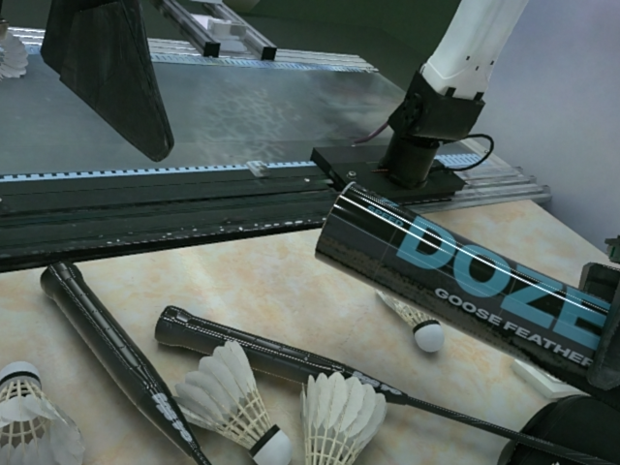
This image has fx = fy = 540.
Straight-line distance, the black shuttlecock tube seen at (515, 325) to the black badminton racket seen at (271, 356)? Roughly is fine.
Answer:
about 18 cm
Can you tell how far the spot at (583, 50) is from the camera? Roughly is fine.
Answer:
about 83 cm
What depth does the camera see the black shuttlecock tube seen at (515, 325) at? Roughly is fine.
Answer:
about 36 cm
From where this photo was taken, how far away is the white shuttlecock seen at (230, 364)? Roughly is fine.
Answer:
about 37 cm
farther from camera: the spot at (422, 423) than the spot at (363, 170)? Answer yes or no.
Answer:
no
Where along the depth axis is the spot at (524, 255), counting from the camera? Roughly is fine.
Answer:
about 70 cm
